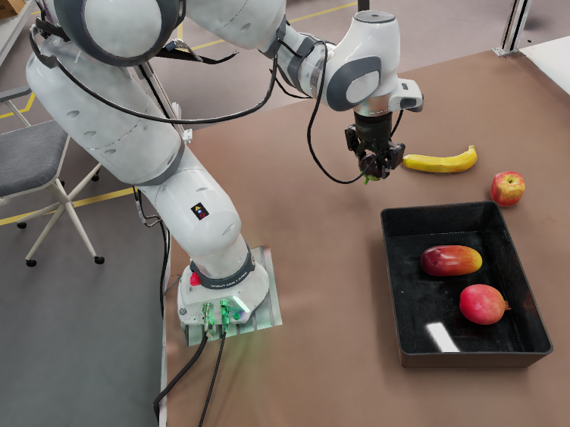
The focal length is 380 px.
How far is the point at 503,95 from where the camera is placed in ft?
3.822

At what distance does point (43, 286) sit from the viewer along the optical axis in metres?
1.993

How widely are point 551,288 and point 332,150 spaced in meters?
0.640

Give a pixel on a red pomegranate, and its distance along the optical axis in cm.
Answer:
(478, 310), 73.2 cm

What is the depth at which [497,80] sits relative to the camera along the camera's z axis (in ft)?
3.973

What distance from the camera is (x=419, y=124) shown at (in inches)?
45.50

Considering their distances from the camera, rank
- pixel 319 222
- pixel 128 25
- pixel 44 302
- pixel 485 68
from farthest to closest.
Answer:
pixel 44 302 > pixel 485 68 > pixel 319 222 > pixel 128 25

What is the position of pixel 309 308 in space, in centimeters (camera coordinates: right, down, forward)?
(5.5, 21.4, 86.3)

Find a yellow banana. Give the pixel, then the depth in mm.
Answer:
[458, 164], 991 mm

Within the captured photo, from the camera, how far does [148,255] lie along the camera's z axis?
78.47 inches

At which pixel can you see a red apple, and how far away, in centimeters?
(509, 190), 88.4 centimeters

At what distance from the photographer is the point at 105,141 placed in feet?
1.515

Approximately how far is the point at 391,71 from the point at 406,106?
0.087 m

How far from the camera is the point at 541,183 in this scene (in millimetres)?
954

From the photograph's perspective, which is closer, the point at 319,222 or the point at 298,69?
the point at 298,69

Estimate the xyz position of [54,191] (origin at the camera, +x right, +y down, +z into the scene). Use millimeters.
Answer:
(-1257, -121, 2063)

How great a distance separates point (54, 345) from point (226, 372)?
138.1cm

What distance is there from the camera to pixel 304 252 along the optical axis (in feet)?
3.134

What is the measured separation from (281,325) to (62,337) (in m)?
1.441

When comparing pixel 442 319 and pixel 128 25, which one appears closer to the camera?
pixel 128 25
